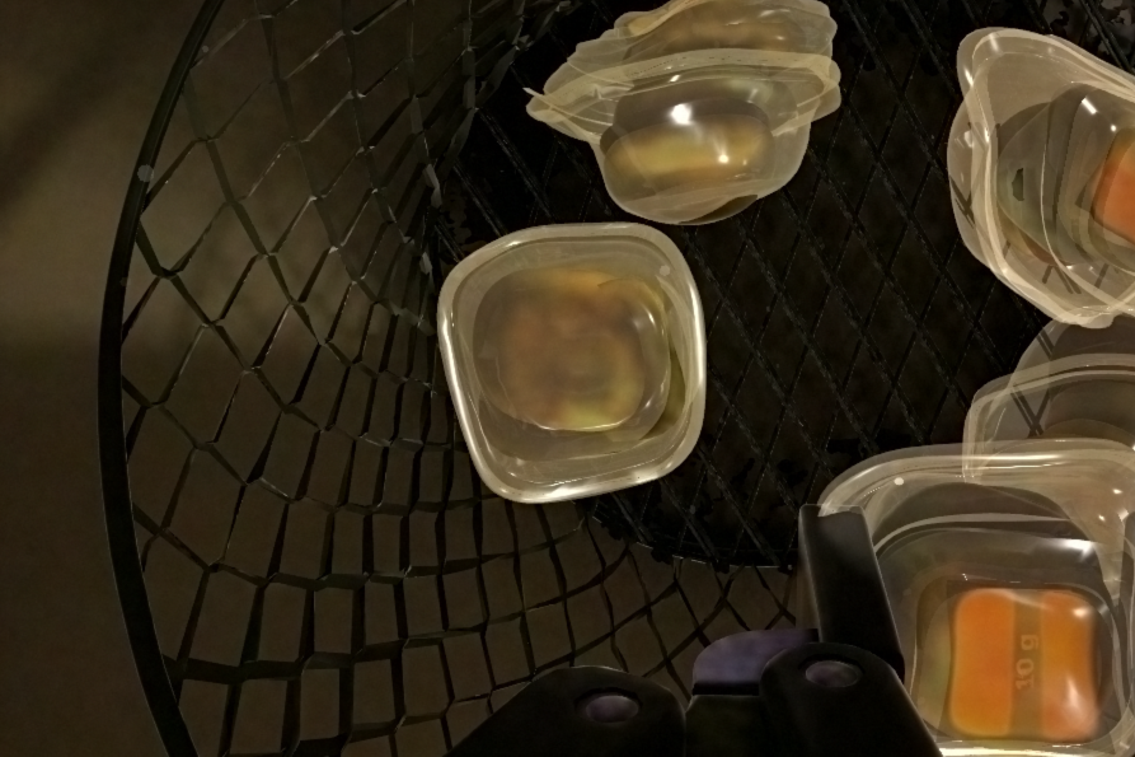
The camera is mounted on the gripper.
Which object, the black wire basket at <498, 139> or the small plastic container at <688, 152>, has more distance to the camera?
The black wire basket
Does the small plastic container at <688, 152> surpass 2.9 inches in width?
No
